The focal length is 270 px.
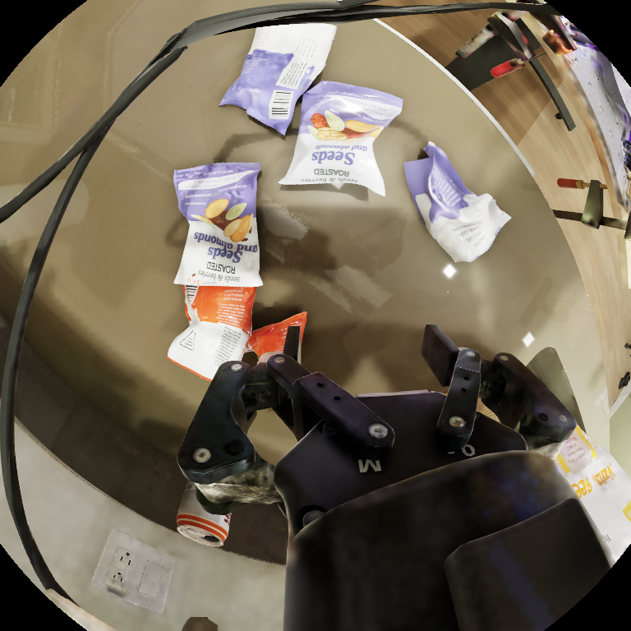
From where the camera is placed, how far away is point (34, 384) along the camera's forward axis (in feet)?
0.809

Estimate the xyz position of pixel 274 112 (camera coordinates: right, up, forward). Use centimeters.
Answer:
(-3.1, 15.0, 15.8)

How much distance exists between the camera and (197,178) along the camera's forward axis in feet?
0.586

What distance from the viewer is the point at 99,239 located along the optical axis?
0.691 feet

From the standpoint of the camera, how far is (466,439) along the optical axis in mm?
65

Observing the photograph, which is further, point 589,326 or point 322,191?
point 589,326

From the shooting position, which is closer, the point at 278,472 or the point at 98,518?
the point at 278,472

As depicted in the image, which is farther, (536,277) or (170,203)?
(536,277)

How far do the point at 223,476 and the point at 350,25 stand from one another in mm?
314

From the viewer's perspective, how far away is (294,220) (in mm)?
213

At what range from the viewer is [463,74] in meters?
0.349

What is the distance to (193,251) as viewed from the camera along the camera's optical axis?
200mm

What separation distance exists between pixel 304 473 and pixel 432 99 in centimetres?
27.5

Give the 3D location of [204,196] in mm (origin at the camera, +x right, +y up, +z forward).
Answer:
(-85, 92, 181)

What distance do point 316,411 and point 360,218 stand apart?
0.575 feet

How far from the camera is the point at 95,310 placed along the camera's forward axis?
0.243 metres

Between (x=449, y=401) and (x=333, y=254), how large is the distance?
0.558ft

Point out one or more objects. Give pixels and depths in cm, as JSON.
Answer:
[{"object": "snack pack", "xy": [459, 217], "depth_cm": 18.2}]
